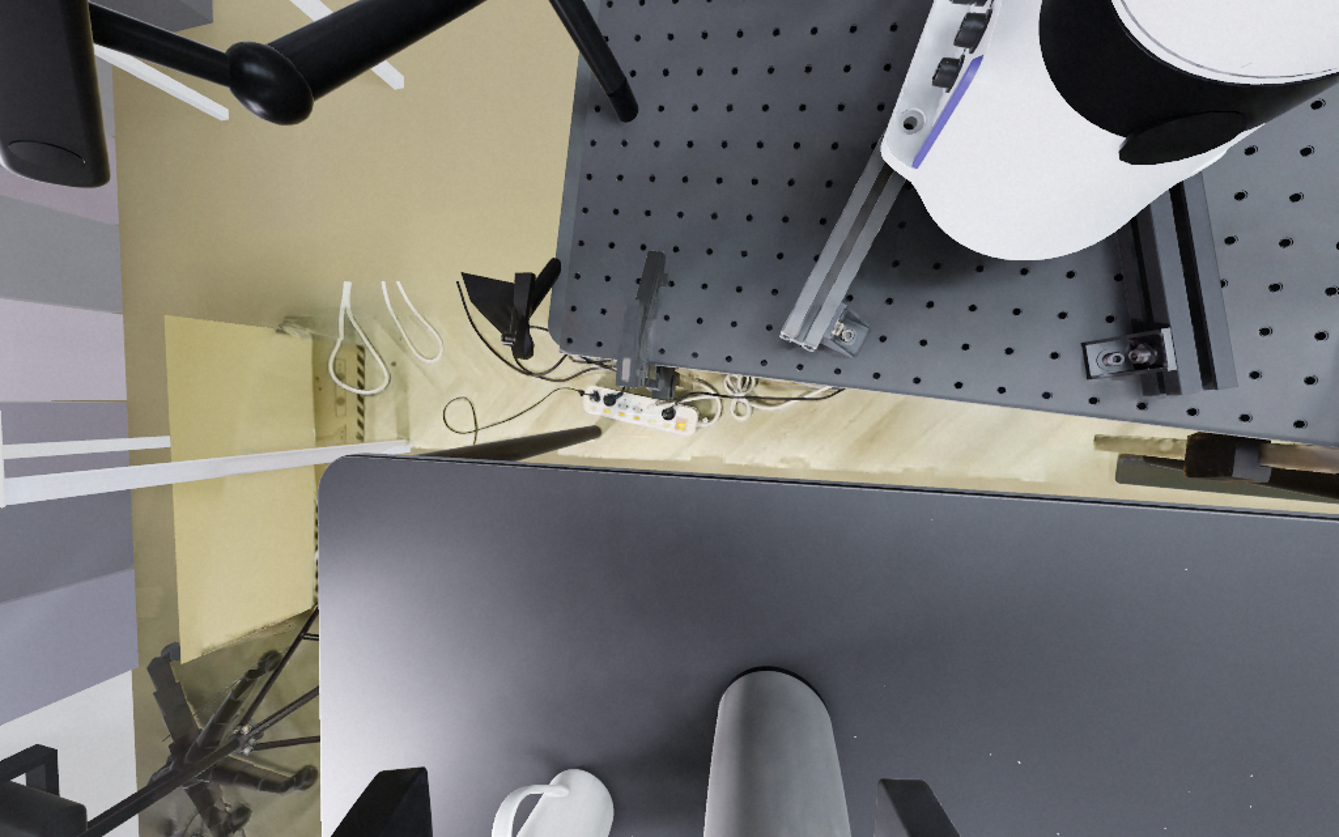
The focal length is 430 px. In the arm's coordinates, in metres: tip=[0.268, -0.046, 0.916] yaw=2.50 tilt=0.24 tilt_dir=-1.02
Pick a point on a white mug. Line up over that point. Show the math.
White mug: at (578, 816)
Going straight down, the gripper lands at: (757, 427)
Error right in the picture ≈ -0.137 m
Error up in the picture ≈ -0.296 m
Picture right, in the arm's axes = (cos(yaw), sin(yaw)) = (cos(2.50), sin(2.50)) = (-0.801, 0.598)
Picture up, in the arm's axes = (-sin(yaw), cos(yaw)) = (-0.598, -0.801)
Move = error right × picture right + error up × picture up = -0.137 × (-0.801, 0.598) + (-0.296) × (-0.598, -0.801) = (0.287, 0.155) m
New position = tip + move = (0.268, -0.046) + (0.287, 0.155) = (0.555, 0.109) m
Distance to move = √(0.287² + 0.155²) = 0.326 m
Lined up before moving (within 0.02 m)? 0.326 ≥ 0.02, so no
